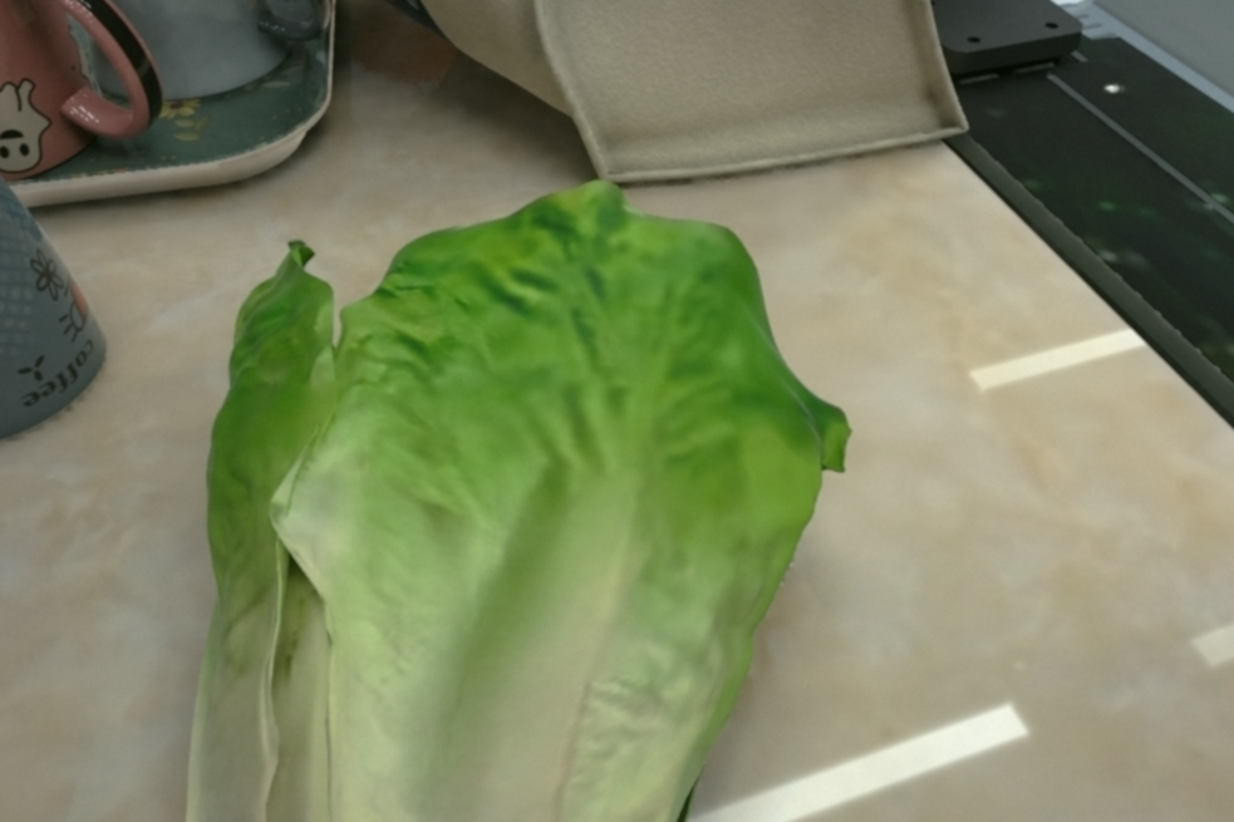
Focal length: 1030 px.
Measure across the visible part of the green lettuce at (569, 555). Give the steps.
Actual span ≈ 11.5 cm
Opposite edges: (207, 534), (788, 569)
Span in pixels = √((788 − 207)² + (569 − 534)²) = 582 px
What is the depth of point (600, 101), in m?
0.392
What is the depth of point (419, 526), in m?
0.186
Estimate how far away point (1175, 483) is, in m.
0.303
